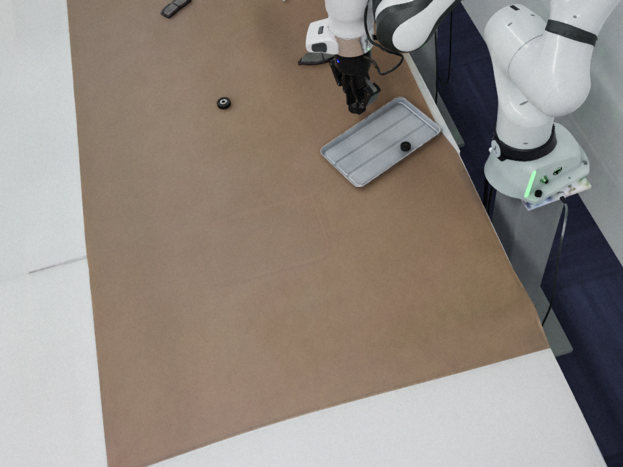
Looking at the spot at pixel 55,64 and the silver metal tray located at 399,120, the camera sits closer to the silver metal tray located at 399,120.
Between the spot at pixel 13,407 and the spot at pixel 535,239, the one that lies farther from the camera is the spot at pixel 535,239.
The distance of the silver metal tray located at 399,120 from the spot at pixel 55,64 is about ninety-one centimetres.
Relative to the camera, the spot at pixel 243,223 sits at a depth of one hundred forty-nine centimetres.
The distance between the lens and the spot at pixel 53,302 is one hundred forty-four centimetres.
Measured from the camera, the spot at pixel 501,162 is one hundred fifty-one centimetres away.
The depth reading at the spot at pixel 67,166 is one hundred sixty-four centimetres.
